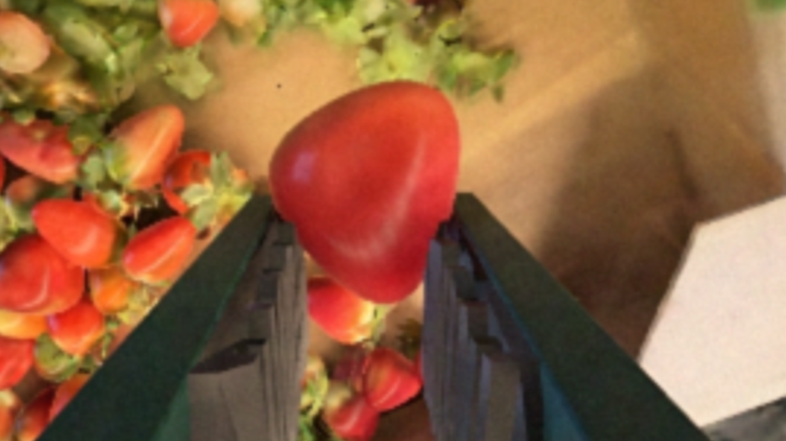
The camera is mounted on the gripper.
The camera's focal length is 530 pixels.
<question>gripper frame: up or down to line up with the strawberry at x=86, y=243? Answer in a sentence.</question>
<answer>In the gripper's own frame, pointing straight at the strawberry at x=86, y=243 requires the gripper to move down.</answer>
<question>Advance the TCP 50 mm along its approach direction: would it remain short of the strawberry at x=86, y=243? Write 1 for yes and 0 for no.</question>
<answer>1</answer>
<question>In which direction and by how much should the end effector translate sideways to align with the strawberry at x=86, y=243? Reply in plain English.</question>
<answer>96 mm to the left to line up with the strawberry at x=86, y=243.</answer>
